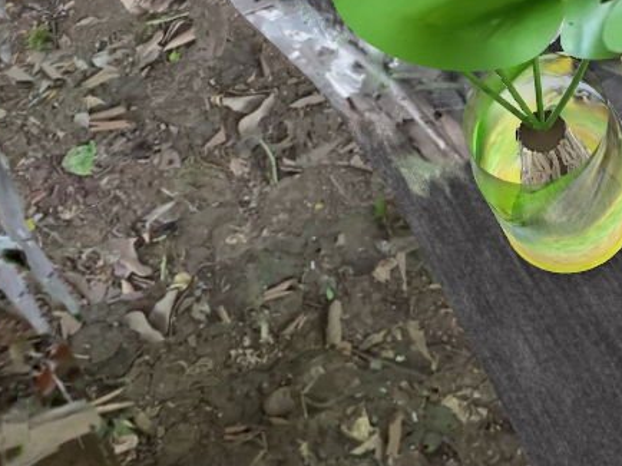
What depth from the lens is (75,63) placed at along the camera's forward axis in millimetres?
1720

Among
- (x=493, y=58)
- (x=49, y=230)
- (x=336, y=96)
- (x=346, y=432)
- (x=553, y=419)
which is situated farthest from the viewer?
(x=49, y=230)

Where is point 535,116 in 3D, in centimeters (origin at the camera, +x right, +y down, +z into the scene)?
(13.1, -6.8, 53.9)

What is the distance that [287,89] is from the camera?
5.201ft

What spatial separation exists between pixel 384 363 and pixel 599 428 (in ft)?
2.503

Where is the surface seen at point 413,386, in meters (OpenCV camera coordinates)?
(0.148, 0.222, 1.350)

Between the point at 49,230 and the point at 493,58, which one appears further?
the point at 49,230

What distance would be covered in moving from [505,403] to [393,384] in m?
0.720

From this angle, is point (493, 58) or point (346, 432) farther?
point (346, 432)

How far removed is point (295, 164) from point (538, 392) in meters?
0.936

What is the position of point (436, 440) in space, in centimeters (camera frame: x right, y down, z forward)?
(17.6, 29.2, 131.2)

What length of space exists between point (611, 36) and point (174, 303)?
117.6 cm

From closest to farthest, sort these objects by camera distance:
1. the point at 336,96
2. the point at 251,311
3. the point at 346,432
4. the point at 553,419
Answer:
1. the point at 553,419
2. the point at 336,96
3. the point at 346,432
4. the point at 251,311

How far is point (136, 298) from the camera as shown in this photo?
1520mm

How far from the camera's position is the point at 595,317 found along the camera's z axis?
641mm

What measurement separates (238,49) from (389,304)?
1.807ft

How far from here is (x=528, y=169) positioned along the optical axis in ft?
1.839

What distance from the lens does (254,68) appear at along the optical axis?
161.9 cm

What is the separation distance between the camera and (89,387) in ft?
4.881

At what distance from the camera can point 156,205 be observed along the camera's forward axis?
5.156ft

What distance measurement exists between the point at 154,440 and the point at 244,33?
716 millimetres

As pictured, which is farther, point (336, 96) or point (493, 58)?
point (336, 96)

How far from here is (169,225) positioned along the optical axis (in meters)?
1.553
